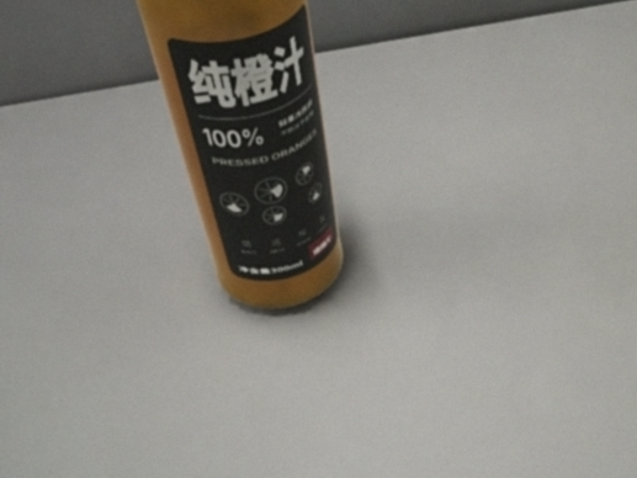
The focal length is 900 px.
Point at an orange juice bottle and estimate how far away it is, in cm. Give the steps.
Pixel: (285, 227)
Opposite edges: (178, 144), (323, 123)
Apparent size = sqrt((323 - 178)^2 + (144 - 123)^2) = 147 px
Physical size: about 5.1 cm
Distance from the camera = focal length * physical size / apparent size = 900 * 5.1 / 147 = 31.2 cm
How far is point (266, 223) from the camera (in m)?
0.328
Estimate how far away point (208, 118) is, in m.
0.294
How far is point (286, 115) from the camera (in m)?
0.300
